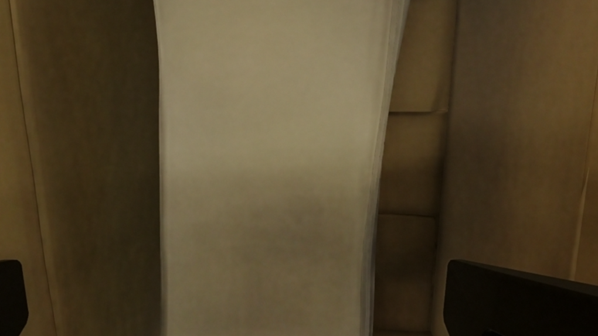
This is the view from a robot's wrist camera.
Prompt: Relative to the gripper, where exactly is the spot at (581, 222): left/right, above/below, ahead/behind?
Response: 84 mm to the right; 8 mm up; 16 mm forward

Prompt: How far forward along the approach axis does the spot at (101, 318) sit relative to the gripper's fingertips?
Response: 65 mm

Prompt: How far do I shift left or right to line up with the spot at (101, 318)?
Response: 63 mm to the left

